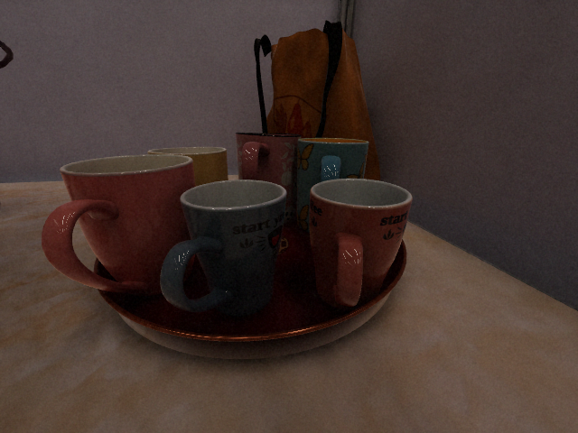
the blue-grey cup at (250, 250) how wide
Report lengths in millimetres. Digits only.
60
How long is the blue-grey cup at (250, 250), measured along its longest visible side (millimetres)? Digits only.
97
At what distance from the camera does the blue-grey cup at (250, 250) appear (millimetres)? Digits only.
141
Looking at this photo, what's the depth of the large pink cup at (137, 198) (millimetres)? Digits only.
147
